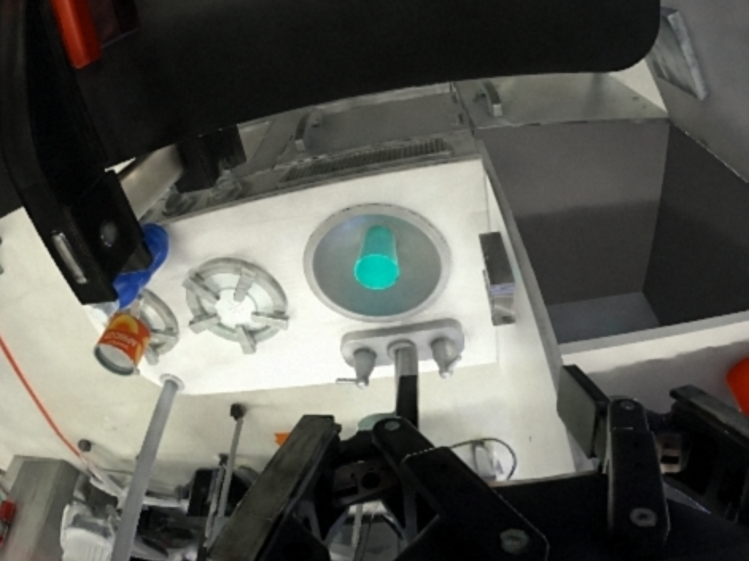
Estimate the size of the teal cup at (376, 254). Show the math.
Physical size ≈ 7.5 cm
Edges: (376, 225), (376, 288)
Size in the image = 288 - 225 = 63 px
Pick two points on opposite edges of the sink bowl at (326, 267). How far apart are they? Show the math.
Physical size ≈ 16.3 cm
Edges: (302, 263), (450, 263)
Size in the image = 450 - 302 = 148 px
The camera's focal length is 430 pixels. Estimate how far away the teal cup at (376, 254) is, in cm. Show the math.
Distance from the camera = focal length × physical size / size in the image = 430 × 7.5 / 63 = 51.2 cm
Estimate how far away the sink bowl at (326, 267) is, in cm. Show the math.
Distance from the camera = focal length × physical size / size in the image = 430 × 16.3 / 148 = 47.4 cm
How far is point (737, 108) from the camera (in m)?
0.26
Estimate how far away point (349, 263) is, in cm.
53.1
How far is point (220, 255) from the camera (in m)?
0.46
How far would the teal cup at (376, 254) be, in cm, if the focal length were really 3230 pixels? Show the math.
Distance from the camera = focal length × physical size / size in the image = 3230 × 7.5 / 63 = 384.5 cm
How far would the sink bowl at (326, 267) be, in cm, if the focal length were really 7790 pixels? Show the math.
Distance from the camera = focal length × physical size / size in the image = 7790 × 16.3 / 148 = 858.0 cm
